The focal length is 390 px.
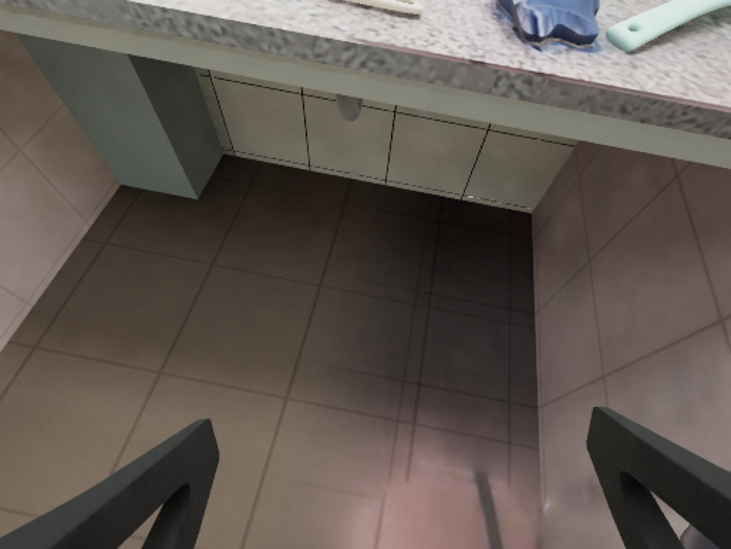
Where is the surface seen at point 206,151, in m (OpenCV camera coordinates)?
(-0.471, -0.371, 1.191)

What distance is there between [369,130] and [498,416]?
2.677 ft

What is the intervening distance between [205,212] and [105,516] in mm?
1206

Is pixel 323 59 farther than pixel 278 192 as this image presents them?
No

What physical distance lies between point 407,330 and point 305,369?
0.897 ft

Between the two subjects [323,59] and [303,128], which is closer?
[323,59]

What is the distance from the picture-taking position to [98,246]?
43.49 inches

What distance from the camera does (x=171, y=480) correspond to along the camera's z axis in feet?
0.291

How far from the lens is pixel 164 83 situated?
93.5 centimetres

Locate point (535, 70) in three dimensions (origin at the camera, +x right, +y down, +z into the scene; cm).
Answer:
(12.1, -14.5, 26.7)

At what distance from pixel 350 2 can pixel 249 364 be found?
0.833 metres

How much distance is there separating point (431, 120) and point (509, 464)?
0.856 m

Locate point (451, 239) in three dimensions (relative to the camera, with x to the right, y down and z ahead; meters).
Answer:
(0.263, -0.107, 1.170)

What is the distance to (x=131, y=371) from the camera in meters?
0.946

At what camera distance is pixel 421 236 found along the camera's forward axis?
46.08 inches

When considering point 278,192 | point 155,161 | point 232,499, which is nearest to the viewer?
point 232,499

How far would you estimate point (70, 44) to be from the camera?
81.6 cm

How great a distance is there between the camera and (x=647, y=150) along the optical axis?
0.295 meters

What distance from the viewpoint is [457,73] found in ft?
0.898

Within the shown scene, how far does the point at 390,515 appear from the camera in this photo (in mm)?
824

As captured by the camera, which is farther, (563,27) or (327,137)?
(327,137)

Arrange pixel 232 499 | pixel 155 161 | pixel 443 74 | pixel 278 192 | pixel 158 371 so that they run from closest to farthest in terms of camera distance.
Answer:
pixel 443 74, pixel 232 499, pixel 158 371, pixel 155 161, pixel 278 192

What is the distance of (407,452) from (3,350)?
3.135 ft
